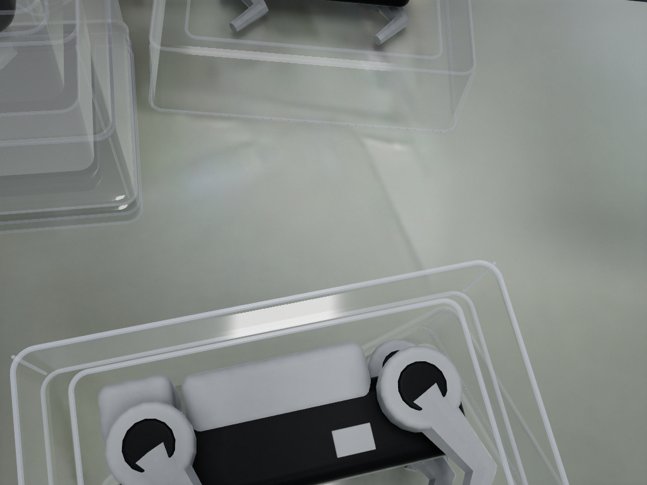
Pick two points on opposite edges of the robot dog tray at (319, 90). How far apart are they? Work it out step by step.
True size ≈ 15.8 cm
Edge pixels: (150, 67), (474, 67)
Size in the image = 474 − 150 = 324 px
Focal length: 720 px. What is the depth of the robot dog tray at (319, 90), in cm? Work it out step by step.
Distance = focal length × true size ÷ size in the image = 720 × 15.8 ÷ 324 = 35.1 cm
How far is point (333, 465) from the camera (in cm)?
21.3
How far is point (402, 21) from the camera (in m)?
0.41
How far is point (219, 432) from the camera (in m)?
0.21
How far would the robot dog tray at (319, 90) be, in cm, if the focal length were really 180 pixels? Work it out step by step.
Distance = focal length × true size ÷ size in the image = 180 × 15.8 ÷ 324 = 8.8 cm
